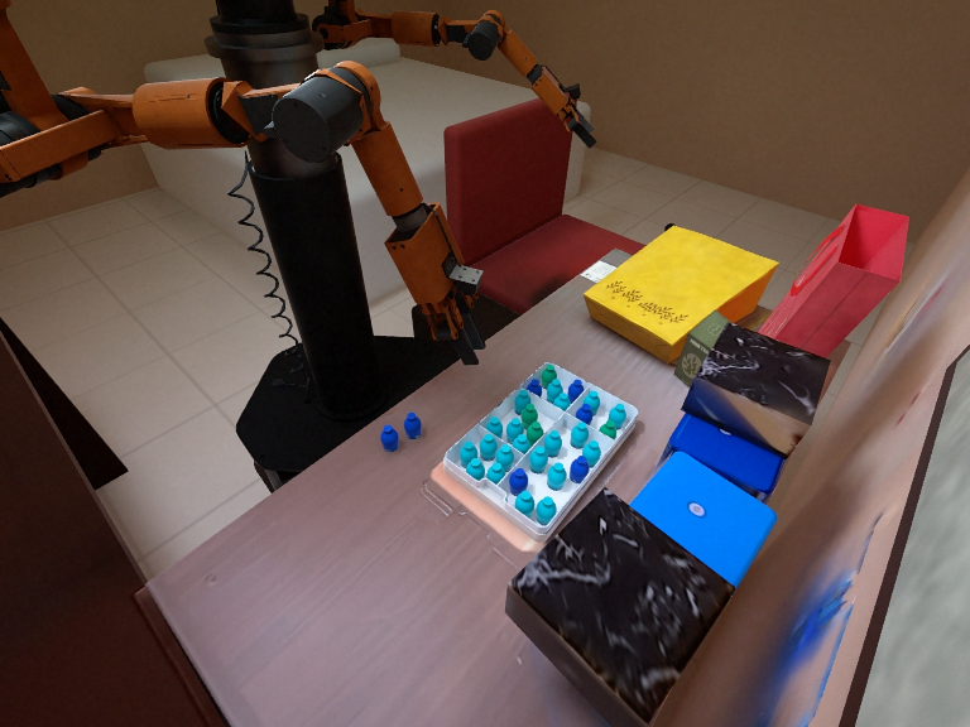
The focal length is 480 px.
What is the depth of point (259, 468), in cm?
123.0
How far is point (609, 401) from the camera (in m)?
0.75
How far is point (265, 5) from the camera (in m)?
0.65
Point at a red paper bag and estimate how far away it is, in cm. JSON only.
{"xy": [814, 311], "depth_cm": 65.9}
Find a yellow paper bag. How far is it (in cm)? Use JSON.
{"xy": [728, 285], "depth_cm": 86.1}
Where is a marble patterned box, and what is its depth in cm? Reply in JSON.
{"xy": [635, 583], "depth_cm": 39.1}
